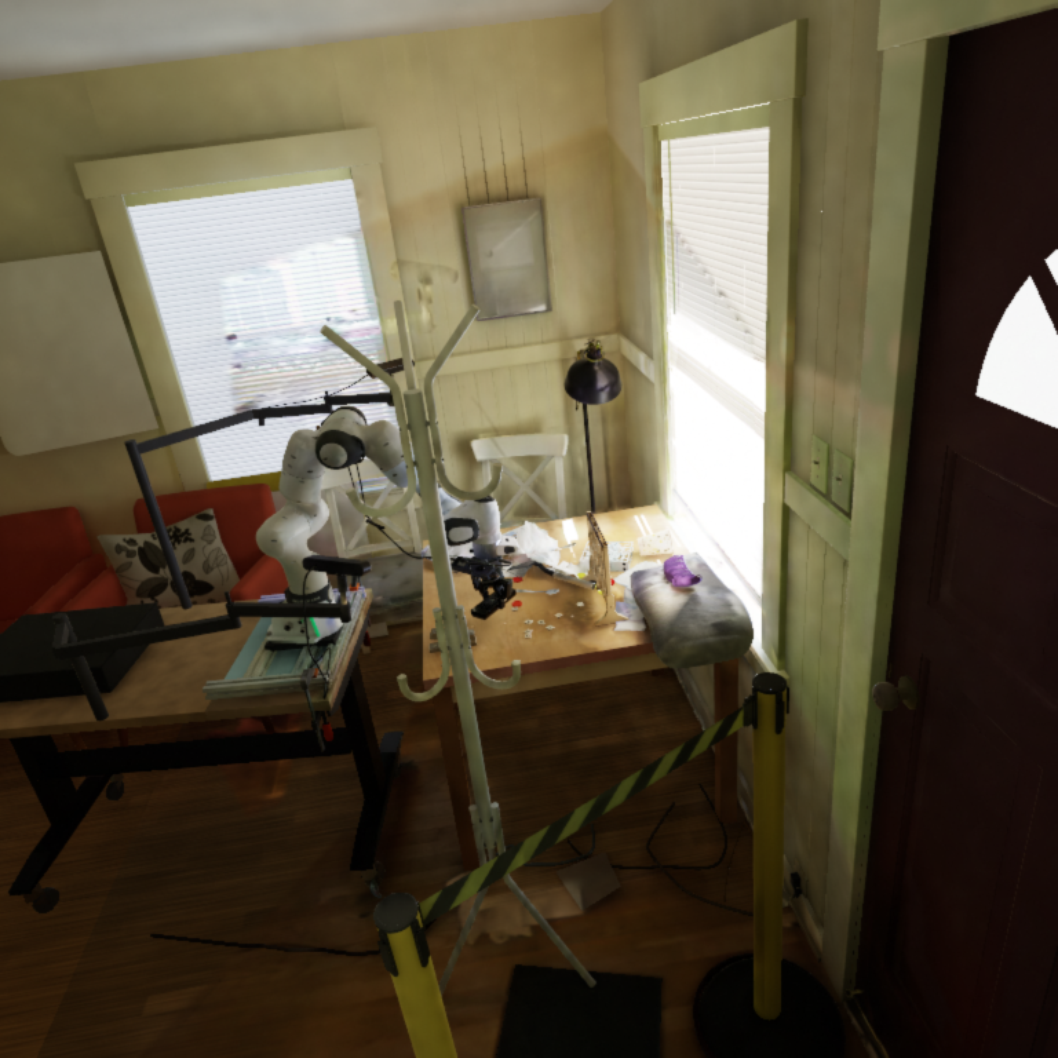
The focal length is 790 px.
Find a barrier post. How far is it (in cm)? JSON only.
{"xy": [433, 1033], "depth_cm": 122.1}
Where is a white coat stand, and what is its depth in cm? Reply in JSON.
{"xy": [480, 810], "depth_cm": 197.2}
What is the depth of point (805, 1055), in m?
1.81
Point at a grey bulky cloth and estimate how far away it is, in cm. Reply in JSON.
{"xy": [697, 623], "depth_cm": 210.4}
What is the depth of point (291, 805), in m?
2.81
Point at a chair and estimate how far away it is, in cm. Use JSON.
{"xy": [548, 448], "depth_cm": 339.4}
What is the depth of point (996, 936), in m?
1.31
